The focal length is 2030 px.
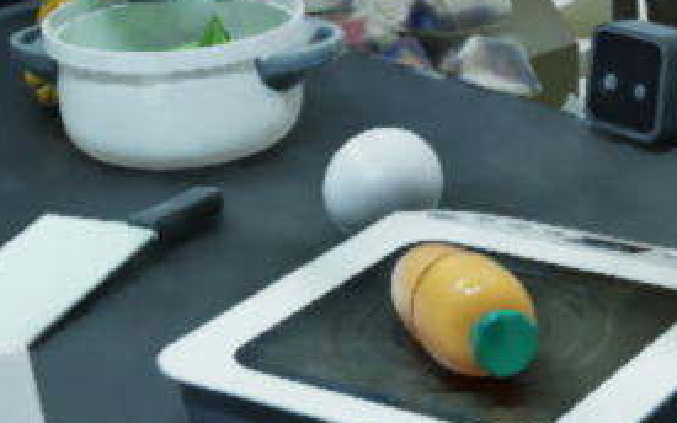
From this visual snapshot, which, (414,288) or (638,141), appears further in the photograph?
(638,141)

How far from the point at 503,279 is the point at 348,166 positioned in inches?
7.59

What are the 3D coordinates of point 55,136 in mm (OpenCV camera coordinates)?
(-130, -35, 944)

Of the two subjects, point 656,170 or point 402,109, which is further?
point 402,109

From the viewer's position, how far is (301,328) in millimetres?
651

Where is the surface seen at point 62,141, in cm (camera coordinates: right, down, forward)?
(-12.6, -3.2, 93.7)

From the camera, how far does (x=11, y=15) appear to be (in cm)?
113.8

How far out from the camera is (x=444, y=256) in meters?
0.612

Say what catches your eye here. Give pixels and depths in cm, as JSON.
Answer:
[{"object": "toy carrot", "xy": [473, 288], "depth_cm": 58.9}, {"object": "toy cleaver", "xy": [52, 254], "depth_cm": 78.7}]

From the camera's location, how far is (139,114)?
87.1 centimetres

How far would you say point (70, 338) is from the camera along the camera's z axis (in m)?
0.737

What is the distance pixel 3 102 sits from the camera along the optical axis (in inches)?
39.23

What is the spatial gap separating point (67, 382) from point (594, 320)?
18.7 cm

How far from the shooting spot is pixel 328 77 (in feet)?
3.281

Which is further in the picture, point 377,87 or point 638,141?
point 377,87

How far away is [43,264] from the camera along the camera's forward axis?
780 millimetres

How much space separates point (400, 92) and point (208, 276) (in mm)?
222

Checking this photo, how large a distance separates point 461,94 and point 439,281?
0.373 m
